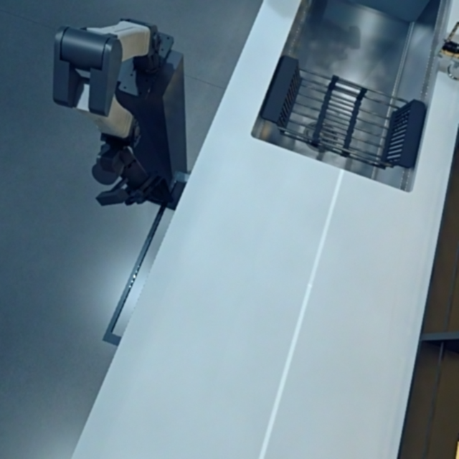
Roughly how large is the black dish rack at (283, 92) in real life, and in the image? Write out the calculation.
Actual size ≈ 41.6 cm
Opposite edges: (268, 90), (418, 141)
Apparent size = √((418 − 268)² + (141 − 90)²) = 158 px
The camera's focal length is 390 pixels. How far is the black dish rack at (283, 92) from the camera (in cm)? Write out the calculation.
Depth = focal length × actual size ÷ apparent size = 390 × 41.6 ÷ 158 = 102.7 cm
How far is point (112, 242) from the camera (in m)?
1.695
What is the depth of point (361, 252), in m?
0.888
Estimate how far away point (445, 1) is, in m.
1.198
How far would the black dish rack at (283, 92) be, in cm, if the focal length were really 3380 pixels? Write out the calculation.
Depth = focal length × actual size ÷ apparent size = 3380 × 41.6 ÷ 158 = 889.9 cm
